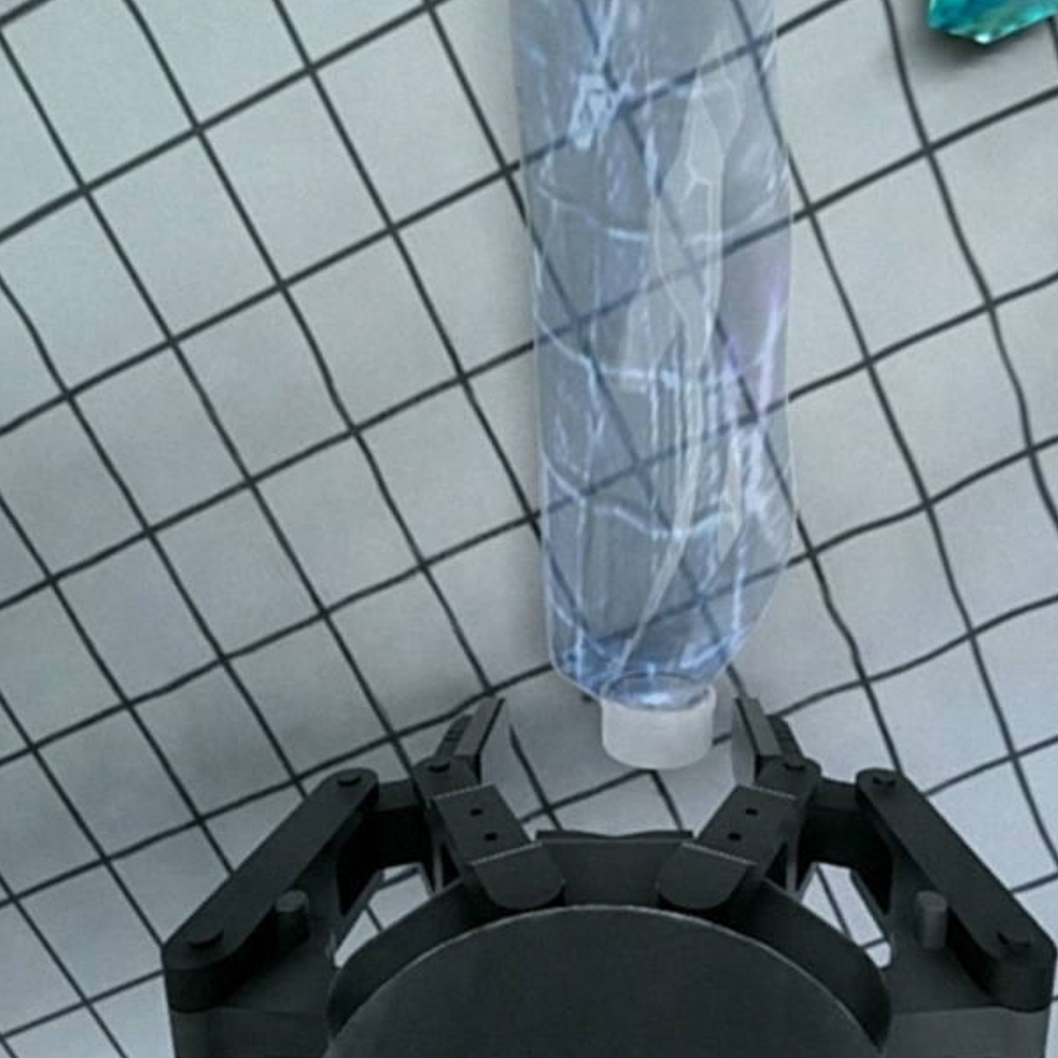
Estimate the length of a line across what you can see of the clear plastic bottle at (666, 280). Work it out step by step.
True size ~ 6.7 cm
Edges: (532, 289), (791, 272)
Size in pixels = sqrt((791 - 532)**2 + (289 - 272)**2) = 260 px
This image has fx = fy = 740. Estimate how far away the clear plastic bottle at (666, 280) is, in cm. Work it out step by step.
Depth = focal length * true size / size in pixels = 740 * 6.7 / 260 = 19.1 cm
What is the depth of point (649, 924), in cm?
8.1
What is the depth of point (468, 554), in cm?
23.8
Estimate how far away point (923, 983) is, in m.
0.12
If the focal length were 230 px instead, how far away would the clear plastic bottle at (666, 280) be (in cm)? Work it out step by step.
Depth = focal length * true size / size in pixels = 230 * 6.7 / 260 = 5.9 cm
